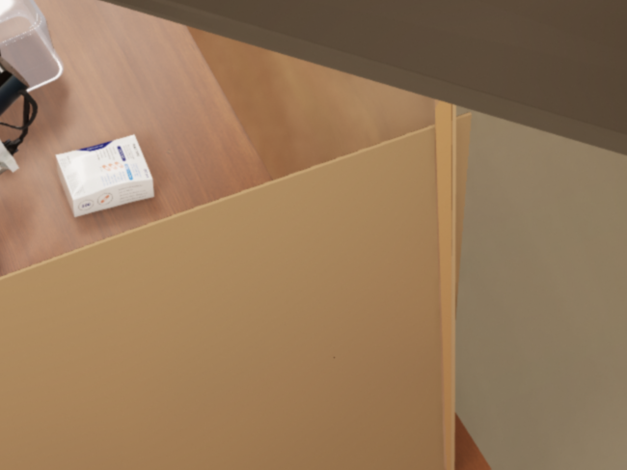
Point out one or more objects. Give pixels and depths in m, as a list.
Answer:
- white box (101,180): 4.486 m

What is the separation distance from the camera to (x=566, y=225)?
5448 mm

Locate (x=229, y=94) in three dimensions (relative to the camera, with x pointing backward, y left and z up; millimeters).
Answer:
(-4606, 110, 184)

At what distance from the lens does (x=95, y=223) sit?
4494mm

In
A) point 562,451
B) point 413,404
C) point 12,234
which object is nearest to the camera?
point 413,404

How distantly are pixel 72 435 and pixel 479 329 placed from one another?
158.1 cm

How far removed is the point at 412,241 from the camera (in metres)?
3.835

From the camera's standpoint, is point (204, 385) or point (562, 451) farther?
point (562, 451)

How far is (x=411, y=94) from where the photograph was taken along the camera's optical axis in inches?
149.33

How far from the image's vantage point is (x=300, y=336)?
3.878m

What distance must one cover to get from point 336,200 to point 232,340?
0.716 ft

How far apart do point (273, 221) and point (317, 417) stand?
1.293ft

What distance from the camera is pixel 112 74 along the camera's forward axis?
15.259ft

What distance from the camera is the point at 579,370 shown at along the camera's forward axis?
5.276 meters

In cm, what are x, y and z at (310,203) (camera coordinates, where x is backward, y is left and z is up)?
(-369.9, 0.4, 3.3)

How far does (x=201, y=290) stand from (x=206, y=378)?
0.531 ft

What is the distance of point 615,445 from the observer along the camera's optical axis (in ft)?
17.029

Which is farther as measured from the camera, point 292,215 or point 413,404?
point 413,404
